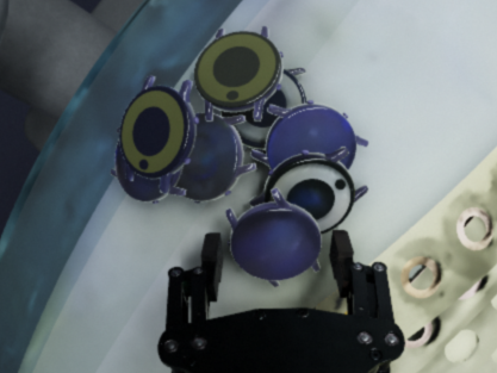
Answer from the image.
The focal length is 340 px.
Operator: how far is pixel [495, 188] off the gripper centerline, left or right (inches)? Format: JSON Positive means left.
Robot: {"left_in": -5.3}
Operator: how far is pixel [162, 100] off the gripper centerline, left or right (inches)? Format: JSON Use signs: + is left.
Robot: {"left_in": 2.2}
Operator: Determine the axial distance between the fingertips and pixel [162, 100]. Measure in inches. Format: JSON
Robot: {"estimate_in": 1.2}
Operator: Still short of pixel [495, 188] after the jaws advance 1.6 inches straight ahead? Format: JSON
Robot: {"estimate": false}
